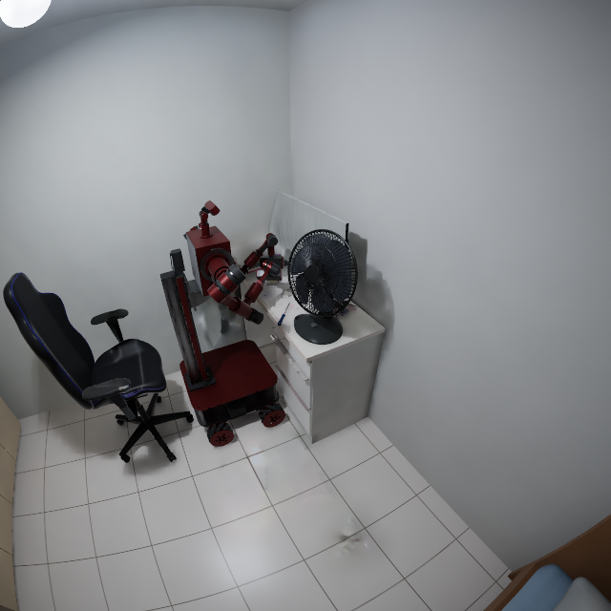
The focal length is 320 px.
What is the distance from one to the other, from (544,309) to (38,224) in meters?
2.63

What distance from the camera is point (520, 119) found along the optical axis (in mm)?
724

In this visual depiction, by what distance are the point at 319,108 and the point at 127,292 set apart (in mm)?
1782

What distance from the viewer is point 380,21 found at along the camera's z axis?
3.322 feet

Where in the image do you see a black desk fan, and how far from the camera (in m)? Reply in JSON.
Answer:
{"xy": [322, 255], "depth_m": 1.434}

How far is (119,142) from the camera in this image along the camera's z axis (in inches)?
59.91

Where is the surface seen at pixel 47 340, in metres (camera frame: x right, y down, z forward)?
(-1.332, 0.180, 1.241)

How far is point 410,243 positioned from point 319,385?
2.872ft

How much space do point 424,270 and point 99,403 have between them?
1839 millimetres

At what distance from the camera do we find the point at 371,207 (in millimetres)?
1550

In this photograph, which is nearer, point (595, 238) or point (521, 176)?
point (595, 238)

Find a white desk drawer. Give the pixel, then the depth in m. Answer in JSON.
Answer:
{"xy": [286, 386], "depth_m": 2.030}

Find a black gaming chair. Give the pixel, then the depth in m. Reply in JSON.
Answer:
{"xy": [36, 313], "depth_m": 1.216}

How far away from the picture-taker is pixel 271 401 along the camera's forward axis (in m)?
2.11

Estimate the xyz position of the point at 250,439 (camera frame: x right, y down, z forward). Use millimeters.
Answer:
(-374, 913, 1996)

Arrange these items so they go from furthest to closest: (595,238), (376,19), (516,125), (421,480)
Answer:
(421,480)
(376,19)
(516,125)
(595,238)

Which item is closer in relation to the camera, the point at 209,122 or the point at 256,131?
the point at 209,122

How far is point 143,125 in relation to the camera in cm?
154.6

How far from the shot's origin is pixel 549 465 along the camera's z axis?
0.89 m

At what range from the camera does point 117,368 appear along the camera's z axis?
171.1cm
